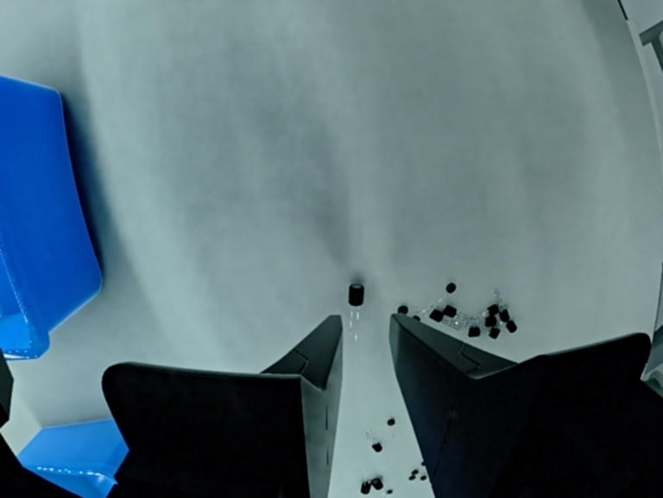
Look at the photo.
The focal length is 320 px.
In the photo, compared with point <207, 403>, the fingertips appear higher.
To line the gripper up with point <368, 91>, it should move 0.1 inches right and 3.3 inches up.
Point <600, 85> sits 6.8 inches from the gripper's fingertips.
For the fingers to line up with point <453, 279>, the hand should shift 1.7 inches right.
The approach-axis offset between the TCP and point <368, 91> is 1.0 inches.
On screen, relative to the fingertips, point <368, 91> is higher.
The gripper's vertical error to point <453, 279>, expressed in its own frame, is 0.3 inches up.
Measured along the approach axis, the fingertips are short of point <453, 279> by 1.1 inches.
